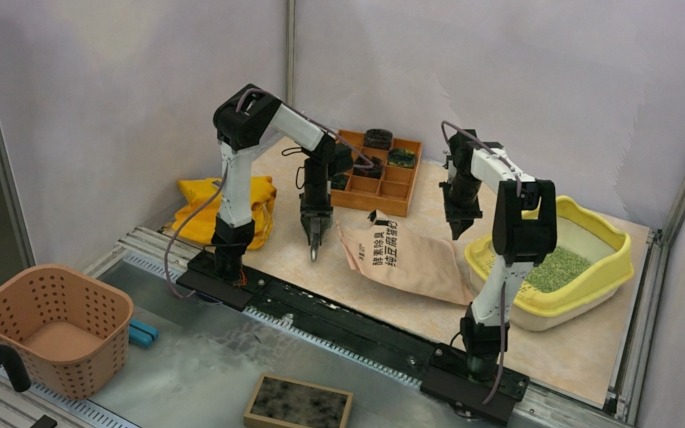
Work out whether the blue rounded block at (143, 339) or the black rolled cloth at (376, 134) is the more distant one.
The black rolled cloth.

Give me the range from the camera to pixel (128, 249). Answer in m.
1.69 meters.

What is the depth value of pixel (19, 124), in m?
1.33 meters.

What depth would a depth sensor at the camera report for pixel (545, 6), in m?
1.77 meters.

Please compare pixel (363, 273) and pixel (644, 228) and say which is nearer to the camera.
Pixel (363, 273).

